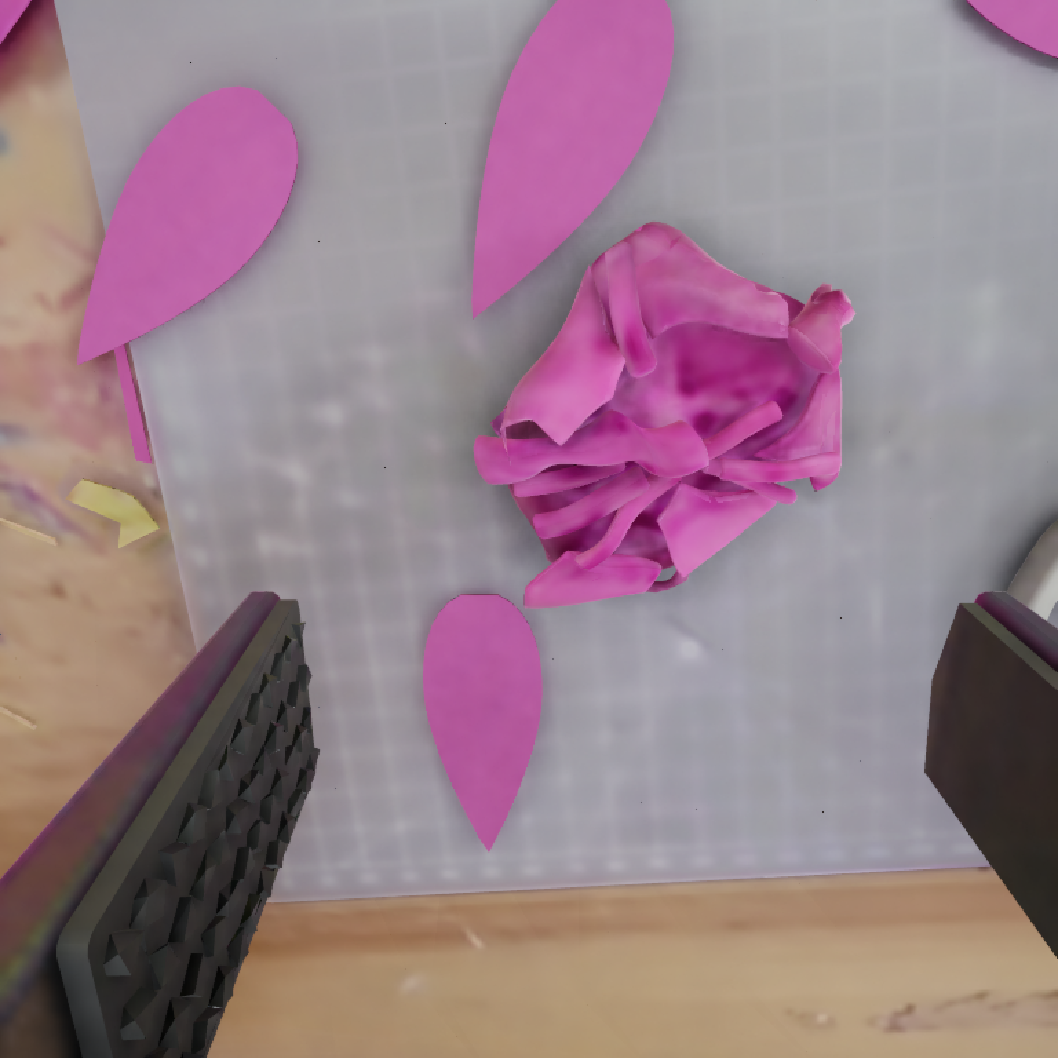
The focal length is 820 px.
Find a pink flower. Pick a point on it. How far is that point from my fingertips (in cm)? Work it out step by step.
Where the fingertips would meet: at (624, 687), depth ≈ 10.1 cm
Pink flower: at (644, 405), depth ≈ 13.6 cm
Ahead = object depth − fingertip depth = 13.6 − 10.1 = 3.5 cm
Right of the fingertips ≈ 0.7 cm
Down from the fingertips ≈ -4.0 cm
Straight-line distance = √(ahead² + right² + down²) = √(3.5² + 0.7² + (-4.0)²) = 5.4 cm
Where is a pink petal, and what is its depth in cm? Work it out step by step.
Location: (492, 697)
Edges: (428, 722), (538, 722)
Size in the image = 538 − 428 = 110 px
Actual size ≈ 2.5 cm
Distance = focal length × actual size / size in the image = 820 × 2.5 / 110 = 18.6 cm
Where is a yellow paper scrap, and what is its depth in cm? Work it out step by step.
Location: (97, 496)
Edges: (80, 480), (141, 535)
Size in the image = √((141 − 80)² + (535 − 480)²) = 82 px
Actual size ≈ 1.7 cm
Distance = focal length × actual size / size in the image = 820 × 1.7 / 82 = 17.0 cm
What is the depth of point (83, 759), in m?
0.20
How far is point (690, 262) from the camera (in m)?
0.13
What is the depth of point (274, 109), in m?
0.15
